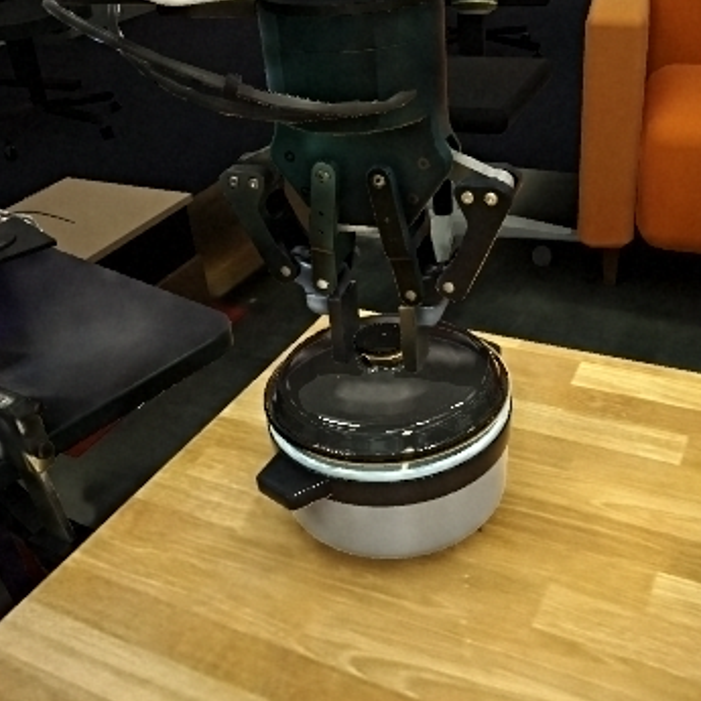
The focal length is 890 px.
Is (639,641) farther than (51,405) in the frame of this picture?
No

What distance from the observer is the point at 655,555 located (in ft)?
1.403

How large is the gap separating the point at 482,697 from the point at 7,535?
332mm

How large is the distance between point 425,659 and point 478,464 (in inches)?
3.55

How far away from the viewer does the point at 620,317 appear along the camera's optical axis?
2.016 metres

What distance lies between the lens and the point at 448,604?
416 millimetres

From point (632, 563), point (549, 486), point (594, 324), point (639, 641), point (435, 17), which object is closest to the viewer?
point (435, 17)

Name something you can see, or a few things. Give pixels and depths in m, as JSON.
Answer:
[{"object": "dark pot lid", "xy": [452, 395], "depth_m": 0.415}]

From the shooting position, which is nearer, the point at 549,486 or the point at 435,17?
the point at 435,17

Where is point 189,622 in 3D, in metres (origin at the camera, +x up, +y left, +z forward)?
(-0.127, 0.075, 0.423)

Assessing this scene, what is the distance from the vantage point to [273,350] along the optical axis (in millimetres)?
2043

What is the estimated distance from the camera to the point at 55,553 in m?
0.498

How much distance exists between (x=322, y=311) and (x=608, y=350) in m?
1.586

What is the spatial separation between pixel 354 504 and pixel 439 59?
20.2cm

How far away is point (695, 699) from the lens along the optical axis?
1.184 ft

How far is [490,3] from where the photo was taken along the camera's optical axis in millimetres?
399

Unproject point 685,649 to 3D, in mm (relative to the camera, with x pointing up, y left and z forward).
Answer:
(-129, -145, 382)

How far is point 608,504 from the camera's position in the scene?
0.460 meters
